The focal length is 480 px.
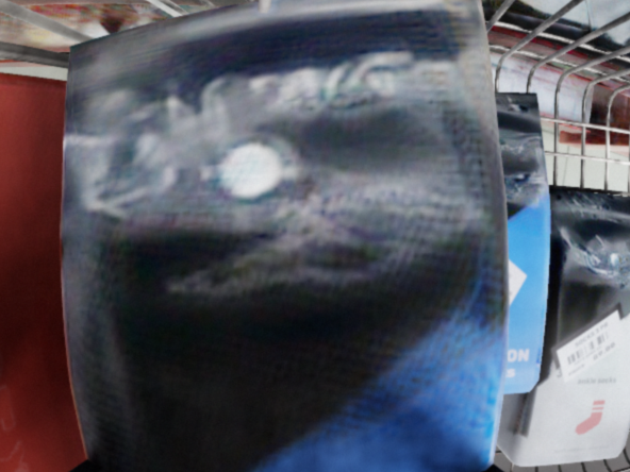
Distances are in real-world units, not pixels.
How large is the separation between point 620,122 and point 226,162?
766 mm

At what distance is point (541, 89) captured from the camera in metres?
0.657

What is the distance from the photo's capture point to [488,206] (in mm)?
86

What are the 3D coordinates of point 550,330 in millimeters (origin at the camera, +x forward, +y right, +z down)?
(275, 151, 58)

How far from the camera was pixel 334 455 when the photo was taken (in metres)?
0.085

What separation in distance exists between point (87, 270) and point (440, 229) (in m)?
0.066

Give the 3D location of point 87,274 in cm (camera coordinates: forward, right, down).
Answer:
(8.3, -4.3, 0.7)

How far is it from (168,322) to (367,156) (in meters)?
0.047

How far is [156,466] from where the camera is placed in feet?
0.275

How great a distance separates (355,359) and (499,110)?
24.9cm

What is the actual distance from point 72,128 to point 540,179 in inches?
10.28

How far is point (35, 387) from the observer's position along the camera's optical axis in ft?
0.469

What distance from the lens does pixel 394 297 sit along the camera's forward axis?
84 millimetres

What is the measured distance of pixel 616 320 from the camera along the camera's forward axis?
0.276m

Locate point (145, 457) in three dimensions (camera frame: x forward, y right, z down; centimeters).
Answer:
(8.3, -3.4, 4.4)

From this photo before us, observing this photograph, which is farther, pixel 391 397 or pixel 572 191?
pixel 572 191

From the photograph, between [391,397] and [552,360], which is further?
[552,360]

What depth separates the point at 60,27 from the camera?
0.155 m

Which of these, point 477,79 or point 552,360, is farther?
point 552,360

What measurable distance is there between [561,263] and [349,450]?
0.808ft

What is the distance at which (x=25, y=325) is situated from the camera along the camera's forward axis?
0.140 meters
